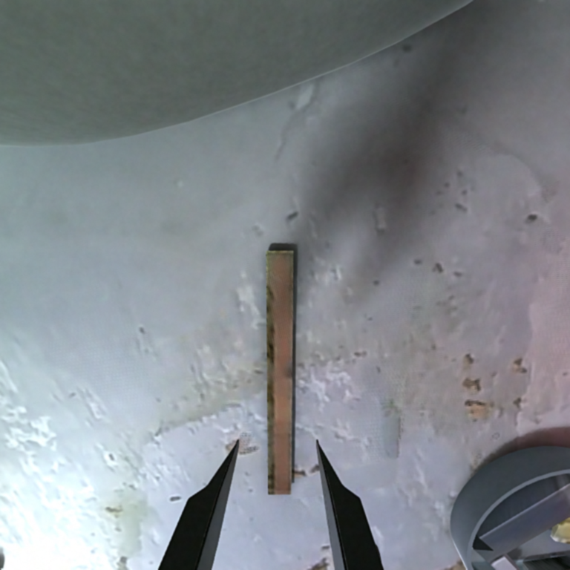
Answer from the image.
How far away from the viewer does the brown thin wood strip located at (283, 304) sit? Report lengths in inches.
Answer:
Maybe 6.2 in.
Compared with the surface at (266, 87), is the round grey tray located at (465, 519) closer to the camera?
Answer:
no
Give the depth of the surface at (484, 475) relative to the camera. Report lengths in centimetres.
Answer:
Approximately 18.2 cm.
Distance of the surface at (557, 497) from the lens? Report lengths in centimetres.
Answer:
16.9 cm or so.
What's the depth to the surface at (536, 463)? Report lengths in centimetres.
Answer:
Close to 17.0 cm.
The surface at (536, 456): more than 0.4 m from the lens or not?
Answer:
no
